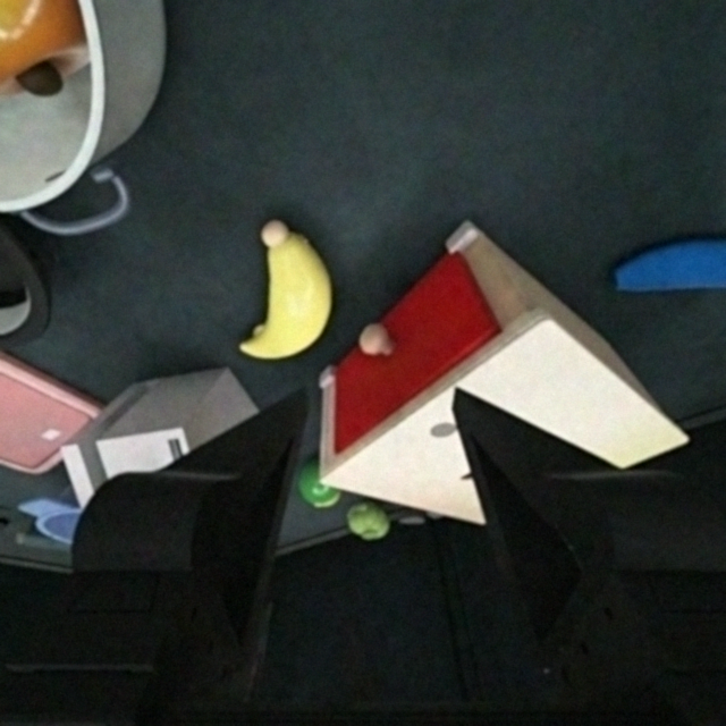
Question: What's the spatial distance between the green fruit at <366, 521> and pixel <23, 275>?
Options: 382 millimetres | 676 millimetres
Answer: 382 millimetres

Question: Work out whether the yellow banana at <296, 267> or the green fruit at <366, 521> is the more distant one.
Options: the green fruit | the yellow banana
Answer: the green fruit

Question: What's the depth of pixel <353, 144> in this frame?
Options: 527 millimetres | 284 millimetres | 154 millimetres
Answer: 154 millimetres

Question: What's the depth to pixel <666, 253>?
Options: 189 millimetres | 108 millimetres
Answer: 189 millimetres

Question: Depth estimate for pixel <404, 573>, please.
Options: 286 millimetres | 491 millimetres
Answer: 491 millimetres

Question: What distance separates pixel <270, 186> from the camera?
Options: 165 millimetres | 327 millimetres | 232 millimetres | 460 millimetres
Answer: 165 millimetres

